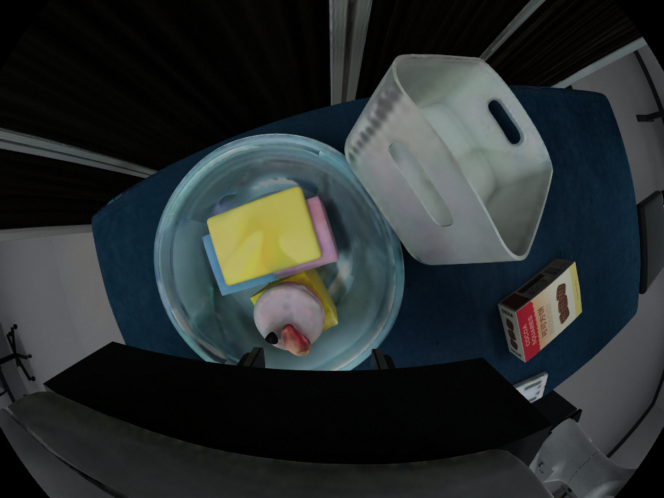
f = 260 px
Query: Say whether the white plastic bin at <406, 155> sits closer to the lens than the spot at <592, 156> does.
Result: yes
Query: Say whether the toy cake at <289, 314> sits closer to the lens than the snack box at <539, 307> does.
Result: yes
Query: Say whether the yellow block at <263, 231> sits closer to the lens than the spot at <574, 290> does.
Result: yes
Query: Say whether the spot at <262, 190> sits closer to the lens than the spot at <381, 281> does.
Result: no
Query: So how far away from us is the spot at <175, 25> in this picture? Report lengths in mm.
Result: 176
